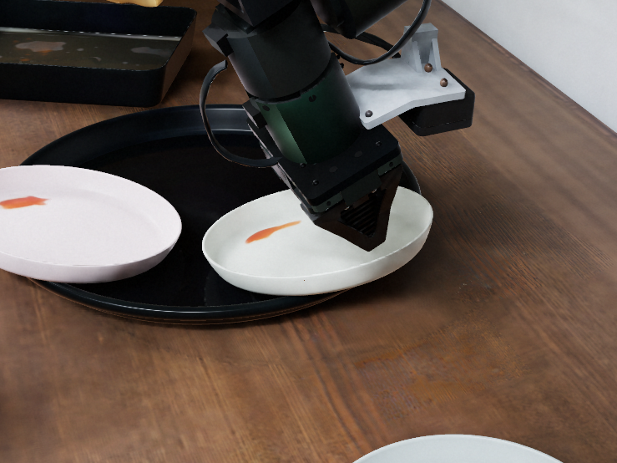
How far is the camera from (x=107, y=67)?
4.294ft

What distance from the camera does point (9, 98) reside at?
125.2 centimetres

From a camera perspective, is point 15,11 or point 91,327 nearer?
point 91,327

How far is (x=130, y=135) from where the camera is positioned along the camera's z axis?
45.88 inches

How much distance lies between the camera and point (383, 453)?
75.6 cm

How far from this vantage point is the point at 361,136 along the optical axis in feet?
2.459

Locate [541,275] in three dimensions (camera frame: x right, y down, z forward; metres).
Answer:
(0.187, 0.035, 0.970)

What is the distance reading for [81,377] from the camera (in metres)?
0.858

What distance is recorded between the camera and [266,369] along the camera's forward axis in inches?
34.02

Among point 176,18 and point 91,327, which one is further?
point 176,18

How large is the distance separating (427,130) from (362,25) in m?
0.092

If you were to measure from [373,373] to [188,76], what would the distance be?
1.818ft

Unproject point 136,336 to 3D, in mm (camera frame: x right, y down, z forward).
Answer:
(-127, 77, 900)

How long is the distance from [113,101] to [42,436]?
20.08 inches

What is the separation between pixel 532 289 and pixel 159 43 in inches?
23.57

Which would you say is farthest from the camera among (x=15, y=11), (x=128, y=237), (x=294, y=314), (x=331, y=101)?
(x=15, y=11)

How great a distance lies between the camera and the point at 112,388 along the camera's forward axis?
847 millimetres
